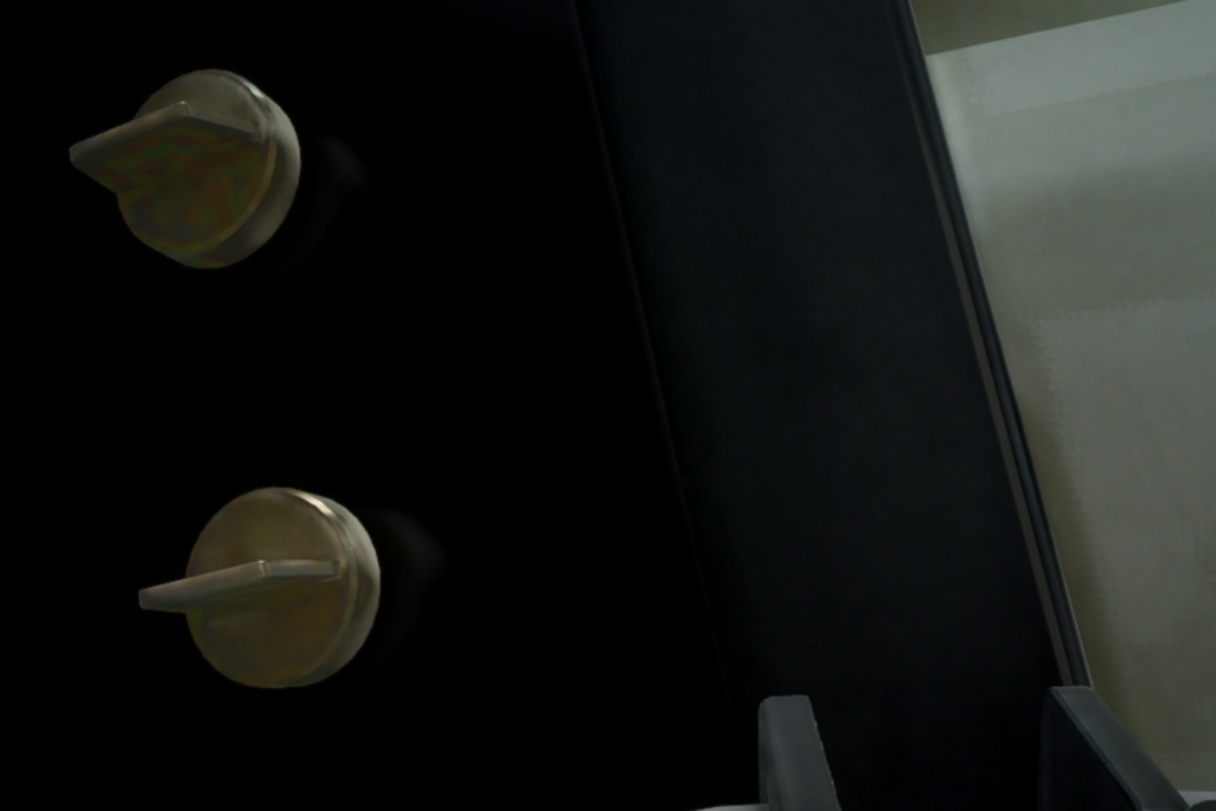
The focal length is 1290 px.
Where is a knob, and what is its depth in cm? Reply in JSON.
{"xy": [296, 625], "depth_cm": 25.3}
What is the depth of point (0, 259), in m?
0.312
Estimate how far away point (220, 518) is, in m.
0.261
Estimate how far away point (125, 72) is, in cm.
30.4
